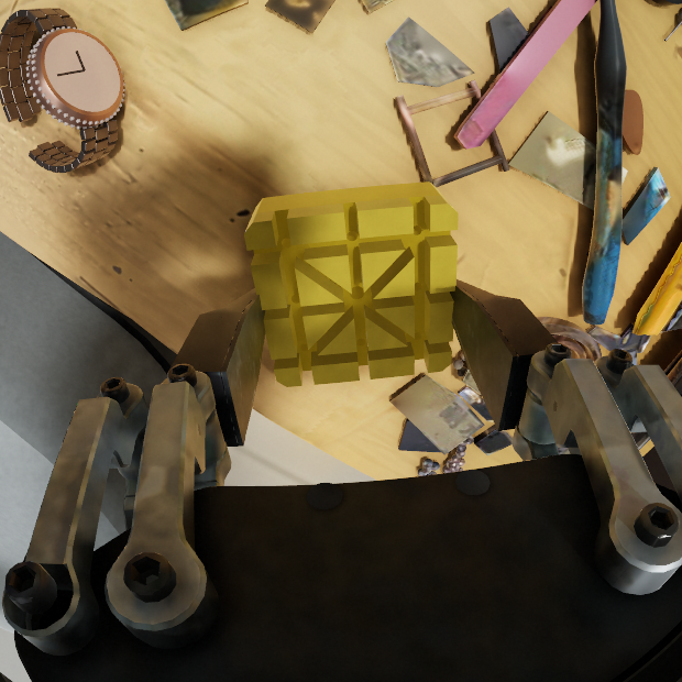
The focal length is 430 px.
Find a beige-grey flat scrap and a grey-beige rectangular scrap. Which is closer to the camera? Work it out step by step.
Beige-grey flat scrap: pixel (565, 151), depth: about 14.4 cm
Grey-beige rectangular scrap: pixel (442, 408), depth: about 19.0 cm
Comparison: 14.4 < 19.0
Answer: beige-grey flat scrap
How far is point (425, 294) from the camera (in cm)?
13.3
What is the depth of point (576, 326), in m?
0.175
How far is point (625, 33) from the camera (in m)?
0.125
